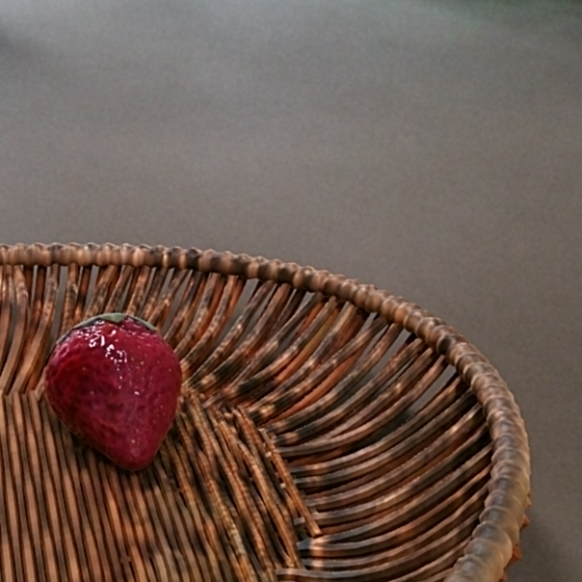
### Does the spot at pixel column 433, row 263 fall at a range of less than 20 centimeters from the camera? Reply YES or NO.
NO

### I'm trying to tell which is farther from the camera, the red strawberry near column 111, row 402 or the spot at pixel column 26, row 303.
the spot at pixel column 26, row 303

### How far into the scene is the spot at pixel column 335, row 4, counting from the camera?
81.0 centimeters

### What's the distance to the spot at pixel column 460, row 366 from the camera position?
22.2 centimeters

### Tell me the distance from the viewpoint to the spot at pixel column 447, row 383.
23.0 centimeters

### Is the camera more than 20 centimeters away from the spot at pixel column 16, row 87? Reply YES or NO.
YES

